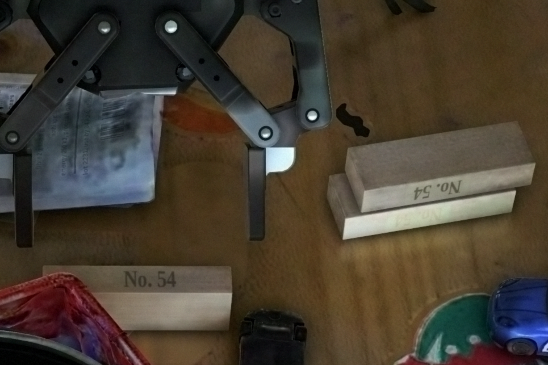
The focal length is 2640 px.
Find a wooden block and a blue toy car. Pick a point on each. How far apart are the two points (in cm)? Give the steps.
Wooden block: pixel (429, 164), depth ≈ 109.9 cm
Blue toy car: pixel (542, 311), depth ≈ 106.6 cm
Gap in the image plane ≈ 7.5 cm
Depth gap = 109.9 - 106.6 = 3.3 cm
Total distance = √(gap in the image plane² + depth gap²) = √(7.5² + 3.3²) = 8.2 cm
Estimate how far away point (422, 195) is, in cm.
110.0
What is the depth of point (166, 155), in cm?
113.3
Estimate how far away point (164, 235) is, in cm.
110.5
